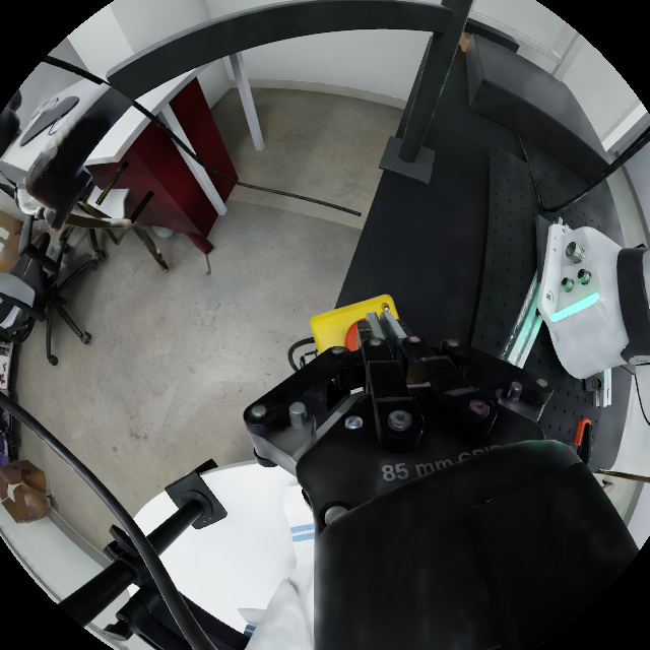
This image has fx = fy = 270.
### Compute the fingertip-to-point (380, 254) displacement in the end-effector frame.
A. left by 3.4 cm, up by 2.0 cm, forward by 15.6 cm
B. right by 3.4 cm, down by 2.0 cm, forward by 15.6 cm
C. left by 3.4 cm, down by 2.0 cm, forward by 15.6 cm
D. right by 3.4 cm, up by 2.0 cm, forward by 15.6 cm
D

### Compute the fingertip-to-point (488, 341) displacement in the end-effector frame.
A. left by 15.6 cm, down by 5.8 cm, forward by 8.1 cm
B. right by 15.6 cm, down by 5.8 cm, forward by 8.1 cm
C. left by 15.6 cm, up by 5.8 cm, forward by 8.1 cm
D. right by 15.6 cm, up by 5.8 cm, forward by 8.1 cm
B

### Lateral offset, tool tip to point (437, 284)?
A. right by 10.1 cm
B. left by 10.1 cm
A

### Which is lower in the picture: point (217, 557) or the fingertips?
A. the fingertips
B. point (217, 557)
B

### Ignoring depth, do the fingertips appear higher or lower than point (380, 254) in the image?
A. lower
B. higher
A

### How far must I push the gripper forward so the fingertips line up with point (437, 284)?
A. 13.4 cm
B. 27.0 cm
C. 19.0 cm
A

